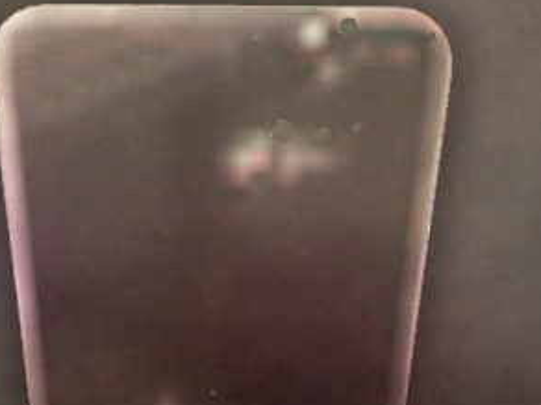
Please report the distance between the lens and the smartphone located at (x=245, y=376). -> ~10.8 centimeters.
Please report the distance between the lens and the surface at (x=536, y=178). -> ~11.1 centimeters.
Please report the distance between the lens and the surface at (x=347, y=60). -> ~9.3 centimeters.
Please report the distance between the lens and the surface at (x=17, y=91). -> ~8.8 centimeters.
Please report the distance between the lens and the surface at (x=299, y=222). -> ~10.0 centimeters.
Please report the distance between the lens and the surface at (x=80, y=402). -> ~10.6 centimeters.
